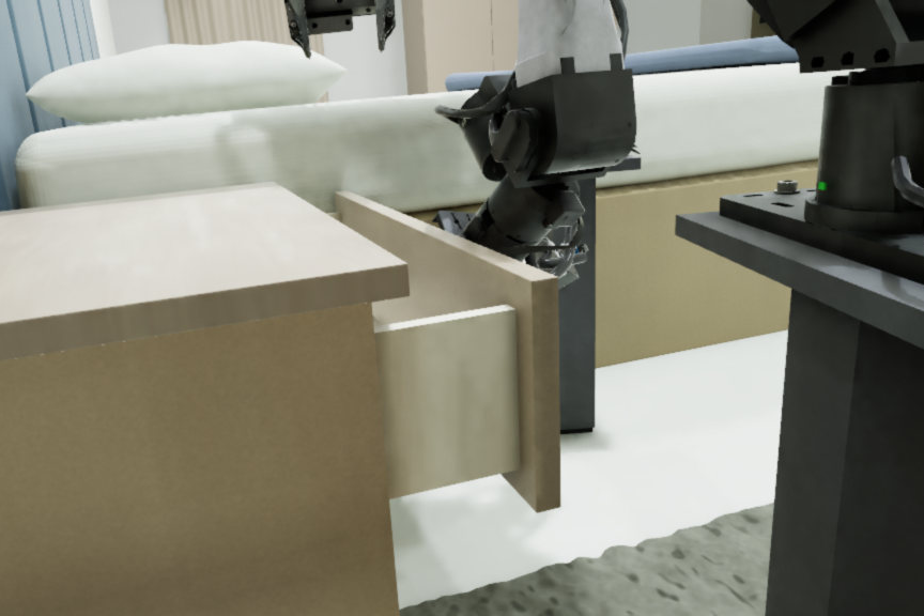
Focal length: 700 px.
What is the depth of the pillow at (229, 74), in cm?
95.2
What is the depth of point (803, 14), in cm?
28.1
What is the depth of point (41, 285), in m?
0.407
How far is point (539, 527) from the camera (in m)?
0.723
